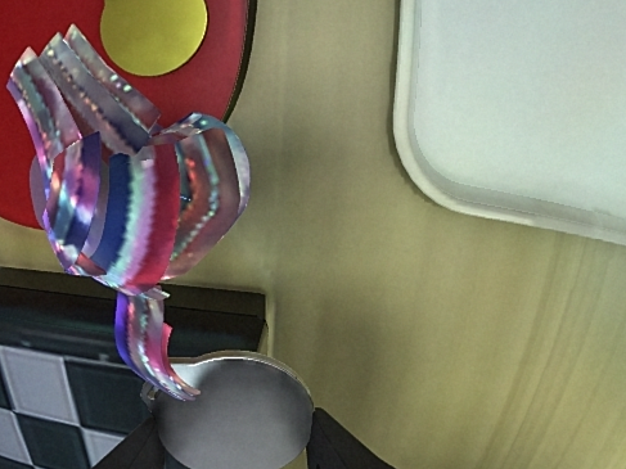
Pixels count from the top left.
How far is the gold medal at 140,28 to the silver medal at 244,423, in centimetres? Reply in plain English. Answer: Straight-line distance, the gold medal at 140,28 to the silver medal at 244,423: 12.9 cm.
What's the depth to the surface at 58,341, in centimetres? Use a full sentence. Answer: Relative to the camera, the surface at 58,341 sits at a depth of 14.4 cm.
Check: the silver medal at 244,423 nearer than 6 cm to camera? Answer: No
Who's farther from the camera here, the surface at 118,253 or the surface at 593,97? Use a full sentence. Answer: Of the two, the surface at 118,253 and the surface at 593,97, the farther is the surface at 593,97.
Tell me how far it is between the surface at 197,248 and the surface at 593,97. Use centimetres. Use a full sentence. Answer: A straight line from the surface at 197,248 to the surface at 593,97 would be 16.5 cm long.
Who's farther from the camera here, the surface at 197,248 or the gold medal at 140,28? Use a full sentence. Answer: Depth comparison of the surface at 197,248 and the gold medal at 140,28: the farther is the gold medal at 140,28.
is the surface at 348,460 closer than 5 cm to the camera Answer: No
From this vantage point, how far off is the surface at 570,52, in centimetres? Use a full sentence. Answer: Measured from the camera, the surface at 570,52 is 14.4 cm away.
